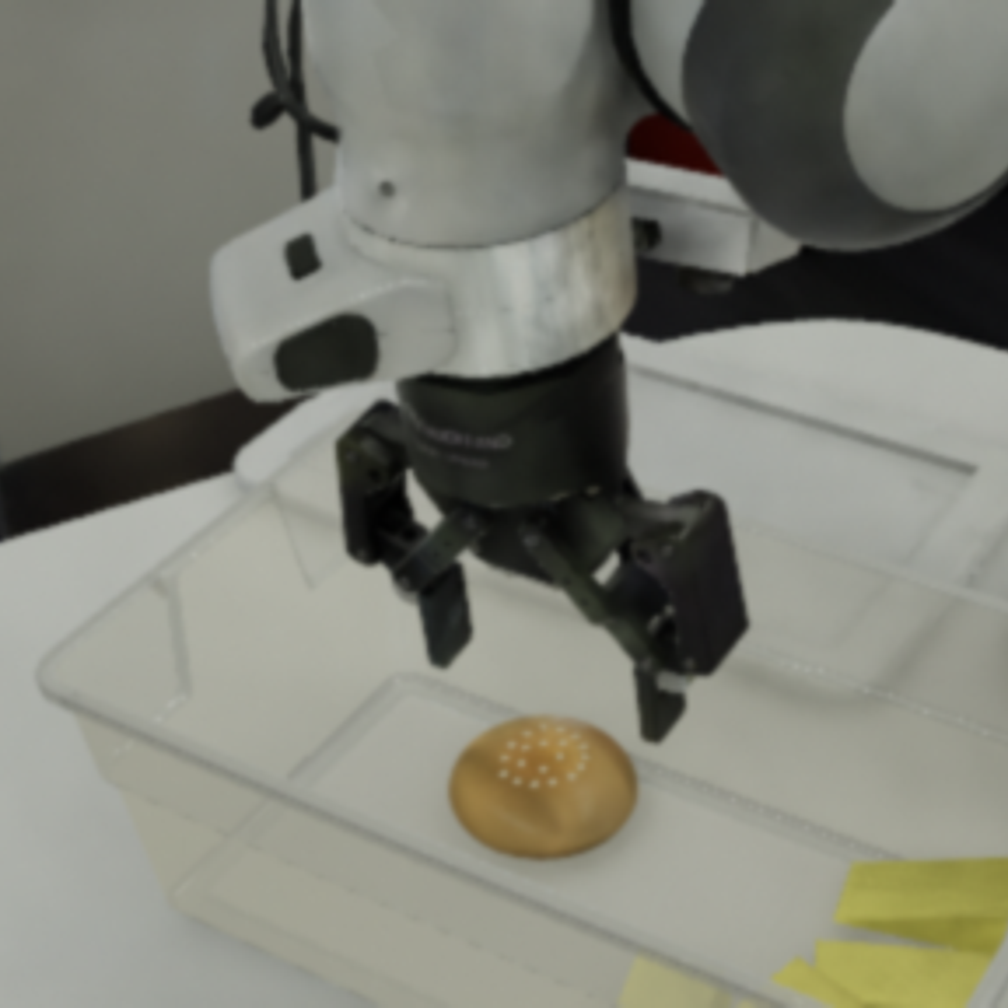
I'd like to know the width of the toy bun near x=526, y=803. Round it. Answer in a sentence. -> The toy bun near x=526, y=803 measures 3 in across.
